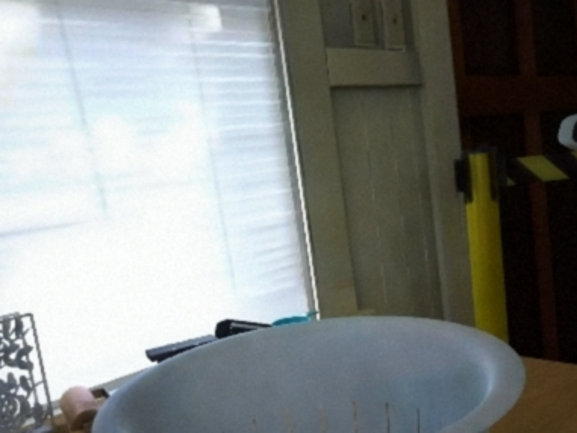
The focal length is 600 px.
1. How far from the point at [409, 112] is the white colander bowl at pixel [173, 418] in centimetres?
113 centimeters.
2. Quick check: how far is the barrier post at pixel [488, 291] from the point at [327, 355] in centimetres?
80 centimeters.
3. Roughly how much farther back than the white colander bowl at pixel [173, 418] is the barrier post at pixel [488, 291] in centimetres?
77 centimeters.
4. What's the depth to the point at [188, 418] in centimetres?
44 centimeters.
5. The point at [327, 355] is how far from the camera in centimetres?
50 centimeters.
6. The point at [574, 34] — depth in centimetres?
202 centimeters.
